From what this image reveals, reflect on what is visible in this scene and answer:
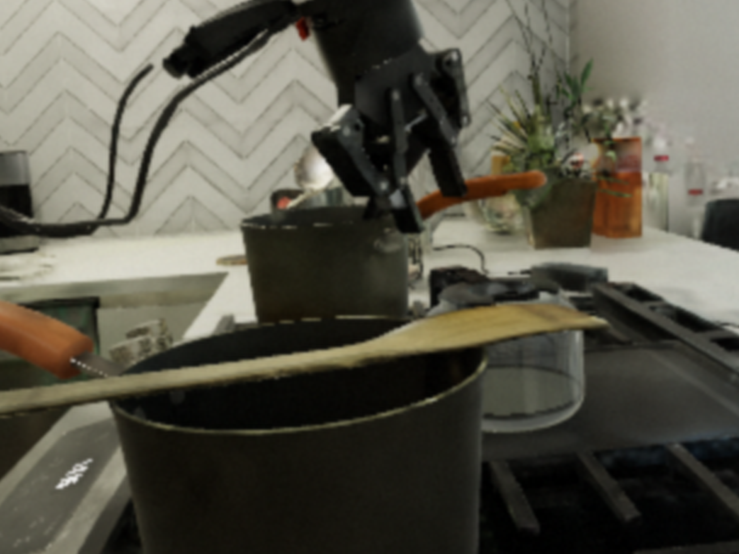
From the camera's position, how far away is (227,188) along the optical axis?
2085mm

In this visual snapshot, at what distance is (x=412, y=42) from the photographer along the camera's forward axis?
1.585 feet

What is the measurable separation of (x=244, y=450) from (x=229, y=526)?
0.106ft

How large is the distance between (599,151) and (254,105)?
3.060 feet

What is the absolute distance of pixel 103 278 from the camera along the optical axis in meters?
1.495

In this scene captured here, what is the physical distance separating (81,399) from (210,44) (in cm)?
26.5

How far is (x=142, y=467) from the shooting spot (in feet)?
1.010

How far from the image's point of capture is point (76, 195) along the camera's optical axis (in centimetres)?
207.2

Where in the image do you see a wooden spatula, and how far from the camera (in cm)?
(543, 319), 38.0 cm

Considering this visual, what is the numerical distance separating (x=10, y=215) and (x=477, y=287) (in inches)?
13.97

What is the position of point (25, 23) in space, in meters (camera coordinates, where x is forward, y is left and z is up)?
(1.986, 0.887, 0.664)

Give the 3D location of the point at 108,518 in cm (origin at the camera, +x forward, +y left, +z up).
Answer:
(46.3, 15.1, -13.9)

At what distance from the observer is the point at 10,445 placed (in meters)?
1.554

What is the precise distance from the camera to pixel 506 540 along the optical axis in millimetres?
503

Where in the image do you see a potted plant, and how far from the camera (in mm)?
(545,215), 1499 mm

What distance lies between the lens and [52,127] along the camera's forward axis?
2.037 meters

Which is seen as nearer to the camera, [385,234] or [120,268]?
[385,234]
